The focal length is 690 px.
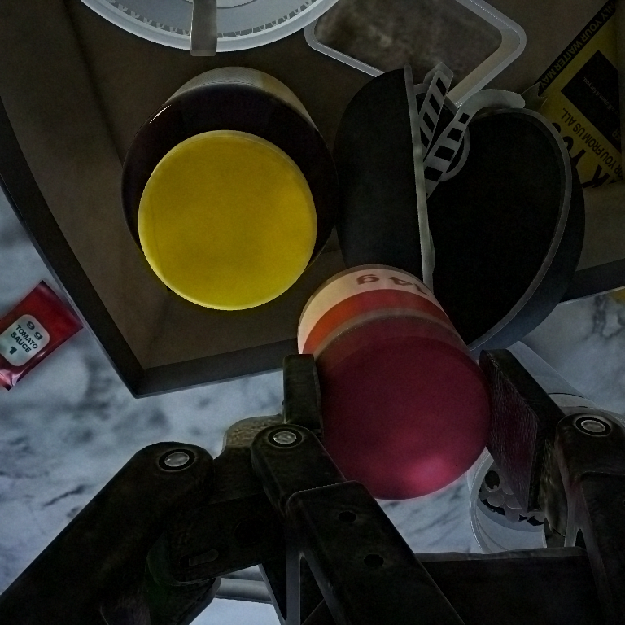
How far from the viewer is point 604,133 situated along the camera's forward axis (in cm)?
37.2

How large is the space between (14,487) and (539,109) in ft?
1.25

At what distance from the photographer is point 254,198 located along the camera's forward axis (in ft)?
0.69

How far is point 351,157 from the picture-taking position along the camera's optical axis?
0.817 ft

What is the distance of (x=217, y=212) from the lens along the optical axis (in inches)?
8.25

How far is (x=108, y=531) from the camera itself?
9.7 centimetres

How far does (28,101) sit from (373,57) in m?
0.17

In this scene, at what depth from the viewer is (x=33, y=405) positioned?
41.0 centimetres

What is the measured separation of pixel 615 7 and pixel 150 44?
9.21 inches

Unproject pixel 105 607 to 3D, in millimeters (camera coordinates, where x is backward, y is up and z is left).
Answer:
(-87, -37, 26)

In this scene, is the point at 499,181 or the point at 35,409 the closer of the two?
the point at 499,181

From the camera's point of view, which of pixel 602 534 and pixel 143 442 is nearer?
pixel 602 534

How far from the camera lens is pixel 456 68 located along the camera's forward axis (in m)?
0.35

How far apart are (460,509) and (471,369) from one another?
0.34 m

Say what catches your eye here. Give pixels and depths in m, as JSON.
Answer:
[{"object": "red sachet", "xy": [31, 332], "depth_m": 0.385}]

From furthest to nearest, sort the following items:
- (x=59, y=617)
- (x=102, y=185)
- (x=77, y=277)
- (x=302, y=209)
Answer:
1. (x=102, y=185)
2. (x=77, y=277)
3. (x=302, y=209)
4. (x=59, y=617)

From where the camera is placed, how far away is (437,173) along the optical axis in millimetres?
279

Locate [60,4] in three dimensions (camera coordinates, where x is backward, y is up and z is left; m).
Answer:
(-0.322, 0.144, 0.118)
